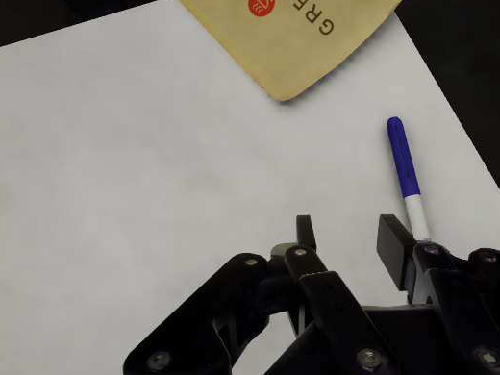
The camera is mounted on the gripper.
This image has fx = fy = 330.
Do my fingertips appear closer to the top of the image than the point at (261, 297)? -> yes
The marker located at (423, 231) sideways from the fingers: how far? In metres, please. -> 0.067 to the right
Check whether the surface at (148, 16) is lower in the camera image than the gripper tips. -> no
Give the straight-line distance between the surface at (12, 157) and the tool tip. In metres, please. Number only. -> 0.266
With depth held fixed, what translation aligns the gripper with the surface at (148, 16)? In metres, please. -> 0.148 to the left, then 0.126 up
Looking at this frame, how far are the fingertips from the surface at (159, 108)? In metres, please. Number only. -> 0.189
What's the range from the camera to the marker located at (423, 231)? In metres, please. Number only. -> 0.228
